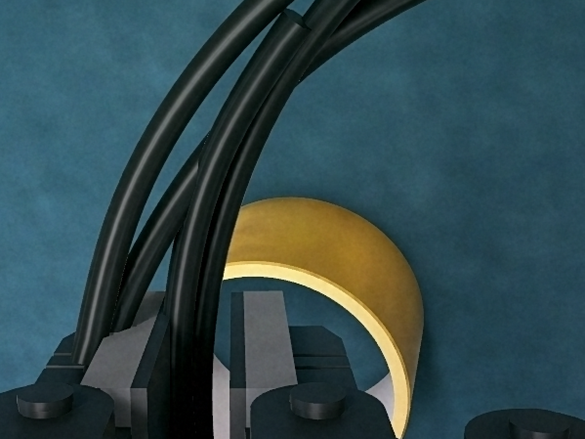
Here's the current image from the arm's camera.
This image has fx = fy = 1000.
(1) When you look at this photo, can you tell me which of the two, point x=466, y=438 or the black coiled cable at x=186, y=202, is positioned farther away from the camera that took it?
Solution: black coiled cable at x=186, y=202
(2) What's the distance from my viewpoint to point x=569, y=278 (metres)? Leave out the unit.
Solution: 0.327
(3) Judging by depth only, is point x=40, y=336 nearer to the viewer than point x=163, y=53?
Solution: No
(4) For the log: distance between the black coiled cable at x=186, y=202 and point x=133, y=142 (metres)? Leave out the unit.
Solution: 0.229
(5) What's the z-distance of point x=546, y=386 from the camera (metres)? Leave out the unit.
Solution: 0.344
